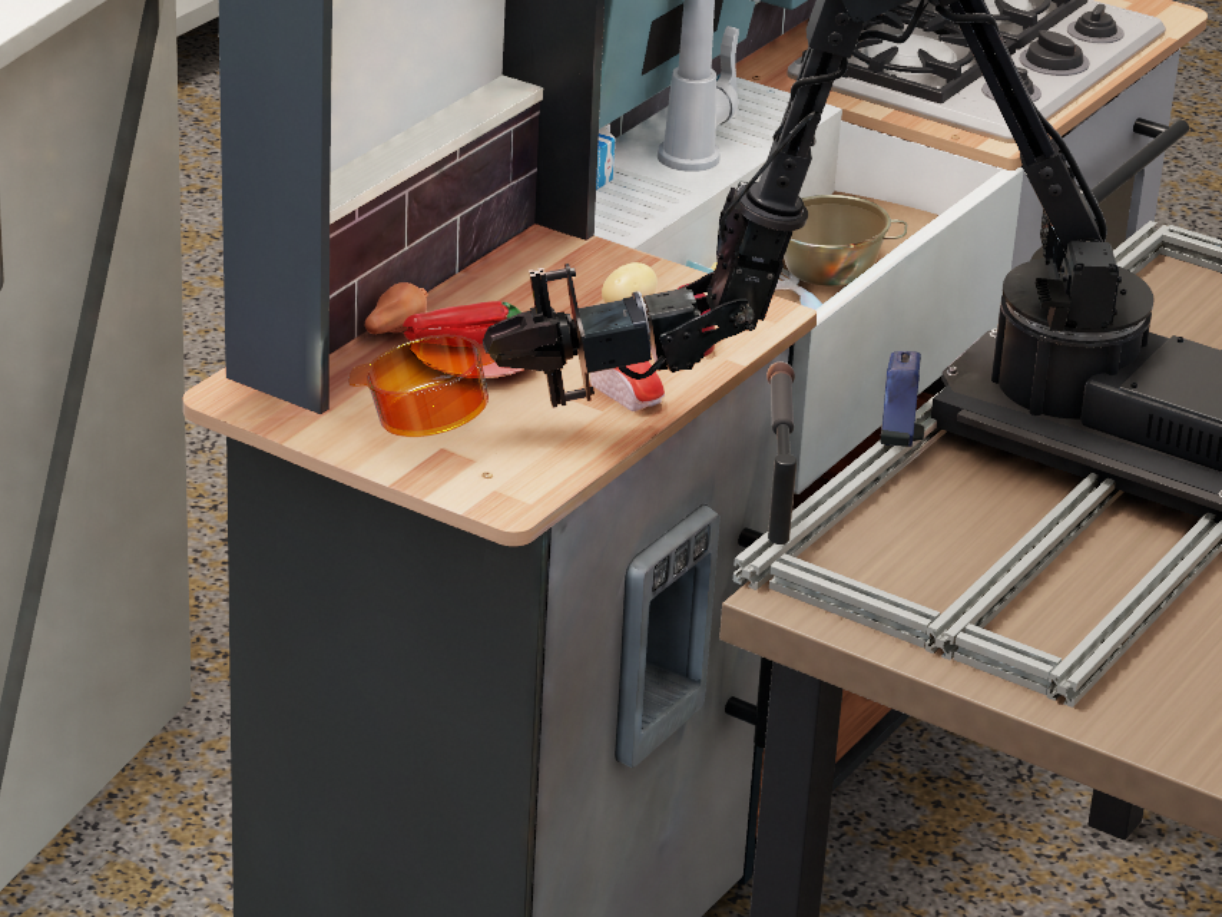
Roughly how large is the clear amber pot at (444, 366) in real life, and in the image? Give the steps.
Physical size ~ 8.7 cm
Edges: (376, 411), (492, 353)
Apparent size = sqrt((492 - 376)**2 + (411 - 353)**2) = 130 px
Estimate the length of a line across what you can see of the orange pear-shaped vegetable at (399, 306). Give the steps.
Physical size ~ 5.0 cm
Edges: (370, 333), (420, 288)
Apparent size = sqrt((420 - 370)**2 + (333 - 288)**2) = 67 px
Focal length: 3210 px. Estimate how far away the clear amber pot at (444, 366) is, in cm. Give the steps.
Distance = focal length * physical size / apparent size = 3210 * 8.7 / 130 = 214.8 cm
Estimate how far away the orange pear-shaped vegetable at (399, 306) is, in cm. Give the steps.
Distance = focal length * physical size / apparent size = 3210 * 5.0 / 67 = 239.6 cm
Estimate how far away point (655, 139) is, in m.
2.585
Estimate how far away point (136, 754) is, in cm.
274.1
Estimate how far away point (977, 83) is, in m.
2.669
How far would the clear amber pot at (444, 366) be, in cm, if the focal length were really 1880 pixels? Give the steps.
Distance = focal length * physical size / apparent size = 1880 * 8.7 / 130 = 125.8 cm
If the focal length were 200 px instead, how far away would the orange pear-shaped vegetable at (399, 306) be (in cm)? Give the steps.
Distance = focal length * physical size / apparent size = 200 * 5.0 / 67 = 14.9 cm
